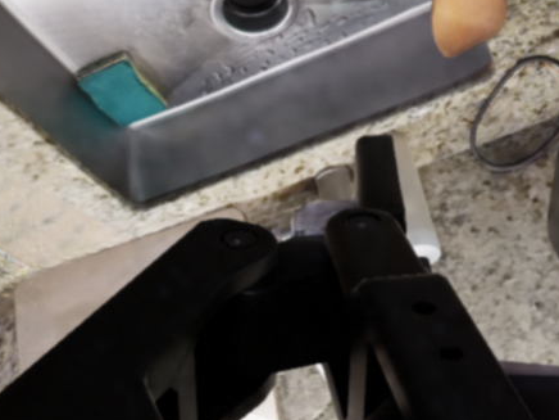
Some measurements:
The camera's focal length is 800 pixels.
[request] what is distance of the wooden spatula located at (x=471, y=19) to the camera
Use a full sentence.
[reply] The camera sees the wooden spatula located at (x=471, y=19) at a depth of 86.2 cm.
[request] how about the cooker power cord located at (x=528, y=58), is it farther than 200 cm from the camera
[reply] no
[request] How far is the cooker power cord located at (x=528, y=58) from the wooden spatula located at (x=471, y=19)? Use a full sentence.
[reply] The 3D distance between the cooker power cord located at (x=528, y=58) and the wooden spatula located at (x=471, y=19) comes to 11.4 cm.
